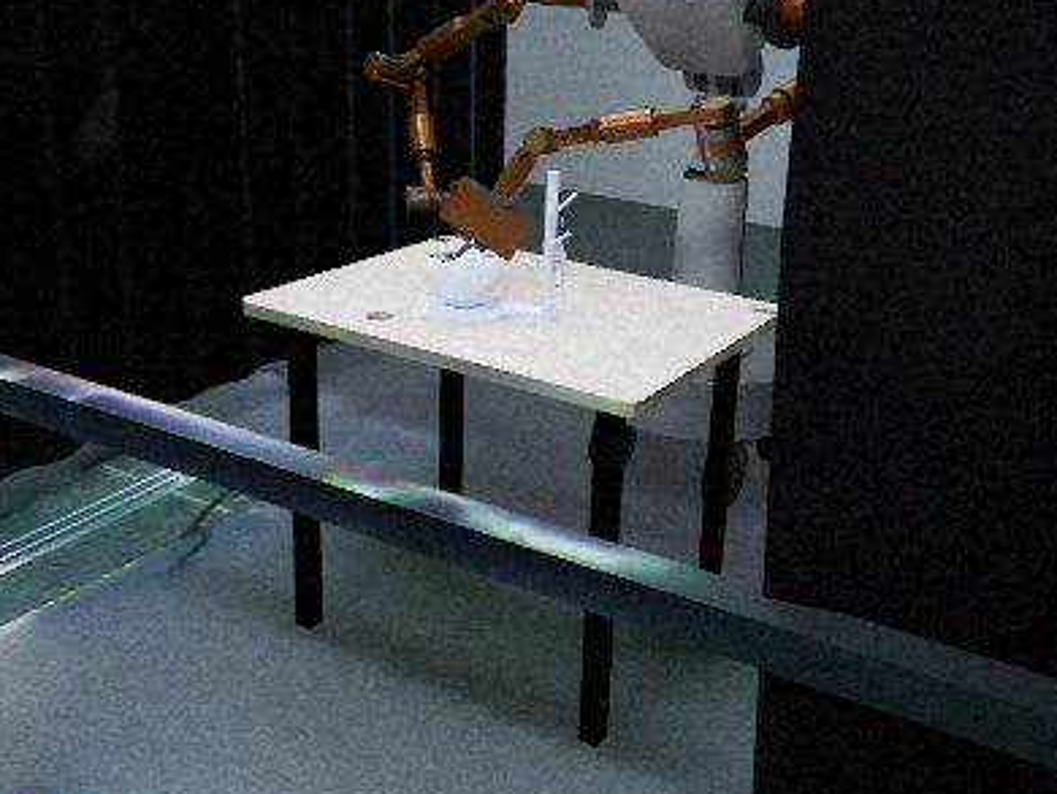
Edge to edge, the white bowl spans 13cm.
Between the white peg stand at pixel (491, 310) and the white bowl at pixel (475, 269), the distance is 8cm.
